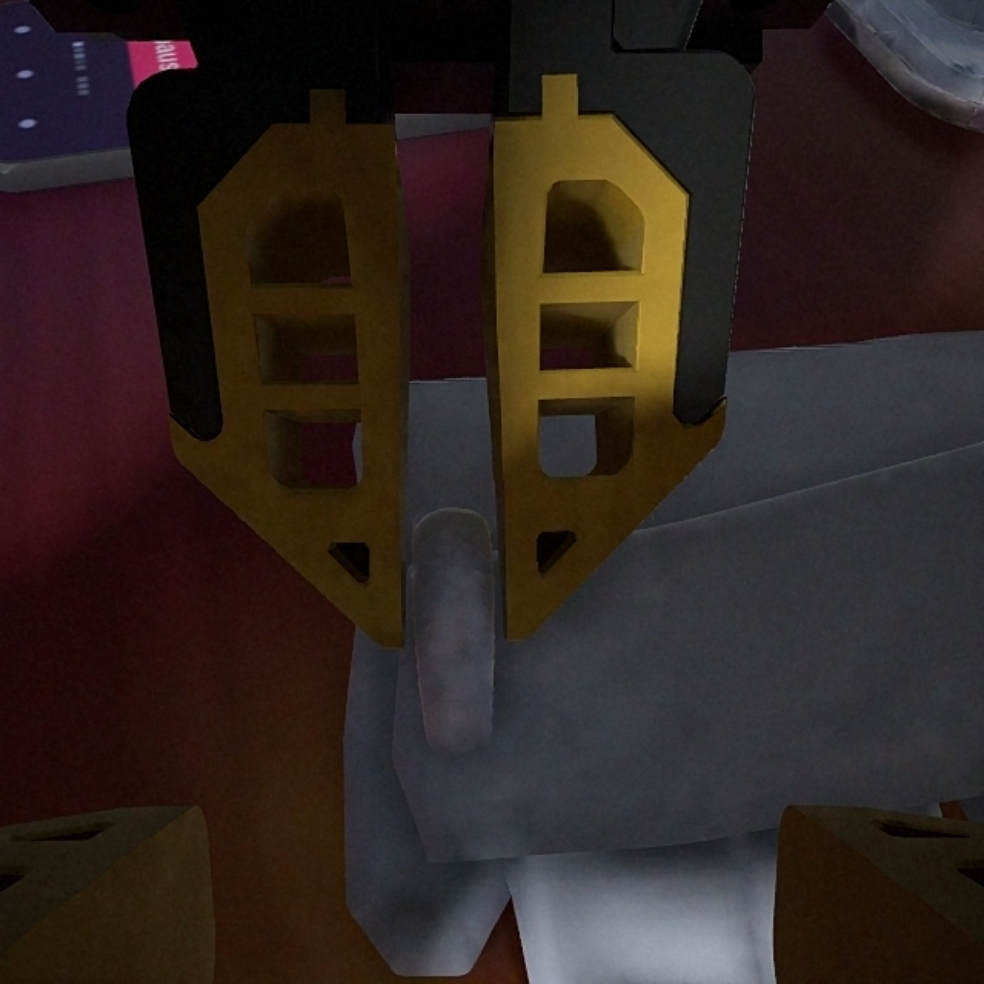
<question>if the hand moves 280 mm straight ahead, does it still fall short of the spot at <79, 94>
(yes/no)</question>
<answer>no</answer>
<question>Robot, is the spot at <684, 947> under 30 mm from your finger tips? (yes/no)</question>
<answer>no</answer>
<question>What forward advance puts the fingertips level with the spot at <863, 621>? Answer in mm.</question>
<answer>58 mm</answer>
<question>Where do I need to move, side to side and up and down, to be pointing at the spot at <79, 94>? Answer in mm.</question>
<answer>91 mm to the left; 61 mm up</answer>
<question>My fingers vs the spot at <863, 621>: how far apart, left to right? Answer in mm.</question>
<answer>46 mm to the right</answer>
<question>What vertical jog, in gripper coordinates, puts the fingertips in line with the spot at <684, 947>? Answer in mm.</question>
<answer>41 mm down</answer>
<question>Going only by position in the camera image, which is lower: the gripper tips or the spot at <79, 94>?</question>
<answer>the gripper tips</answer>
